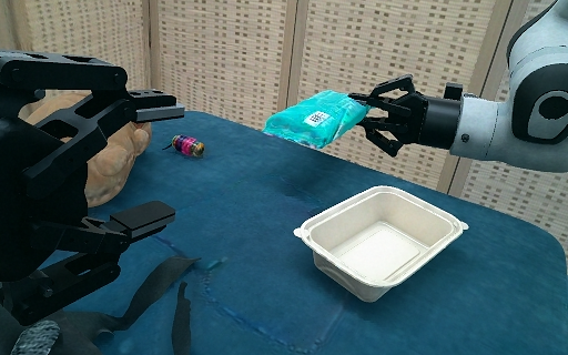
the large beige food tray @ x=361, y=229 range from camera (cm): 55.7
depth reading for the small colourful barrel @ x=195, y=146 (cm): 68.3
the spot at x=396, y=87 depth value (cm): 64.3
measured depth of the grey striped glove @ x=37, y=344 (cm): 29.9
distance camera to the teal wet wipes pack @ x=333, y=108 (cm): 63.2
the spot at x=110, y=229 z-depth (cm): 26.0
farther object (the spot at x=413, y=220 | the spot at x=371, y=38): spot at x=371, y=38
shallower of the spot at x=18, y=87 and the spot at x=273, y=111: spot at x=18, y=87
